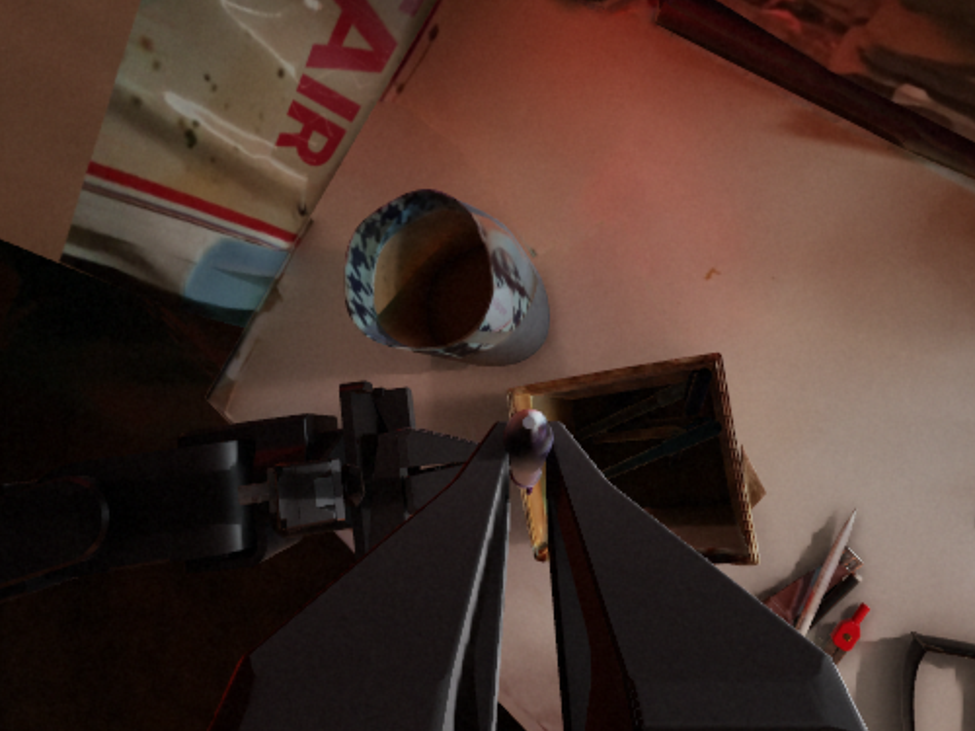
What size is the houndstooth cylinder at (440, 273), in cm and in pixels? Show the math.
Actual span ~ 16.9 cm
Opposite edges: (345, 253), (547, 297)
Span in the image = sqrt((547 - 345)**2 + (297 - 253)**2) = 207 px
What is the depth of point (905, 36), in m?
0.389
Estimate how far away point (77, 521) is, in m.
0.262
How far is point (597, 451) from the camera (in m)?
0.464
